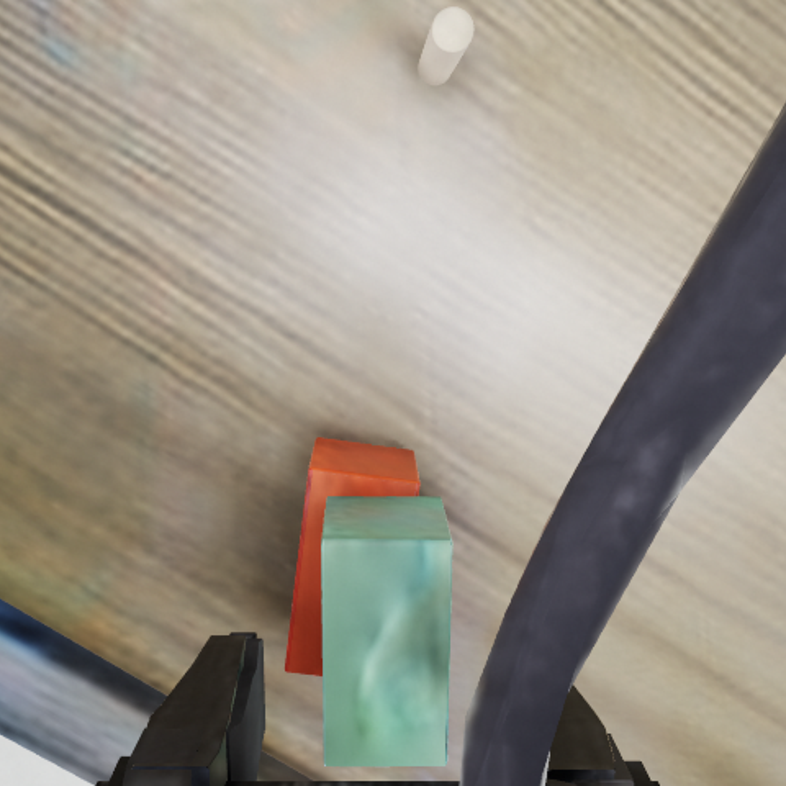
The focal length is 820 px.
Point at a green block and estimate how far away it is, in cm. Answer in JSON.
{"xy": [408, 624], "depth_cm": 19.2}
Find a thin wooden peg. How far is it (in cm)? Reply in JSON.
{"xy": [452, 23], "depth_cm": 17.3}
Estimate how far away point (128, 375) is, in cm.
23.8
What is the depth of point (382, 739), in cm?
19.8
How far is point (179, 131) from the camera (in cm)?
22.4
